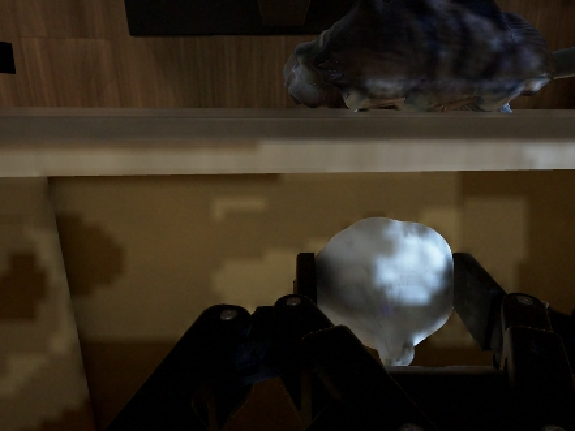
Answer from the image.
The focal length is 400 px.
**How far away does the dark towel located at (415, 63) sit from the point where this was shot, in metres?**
0.172 metres.

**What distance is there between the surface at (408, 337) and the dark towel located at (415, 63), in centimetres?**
11.8 centimetres.

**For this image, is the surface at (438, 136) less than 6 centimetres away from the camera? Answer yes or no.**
No.

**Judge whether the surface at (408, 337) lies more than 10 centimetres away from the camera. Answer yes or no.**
Yes.

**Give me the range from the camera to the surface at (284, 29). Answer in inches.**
31.4 inches.

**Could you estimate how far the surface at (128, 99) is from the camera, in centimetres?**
94.8 centimetres.

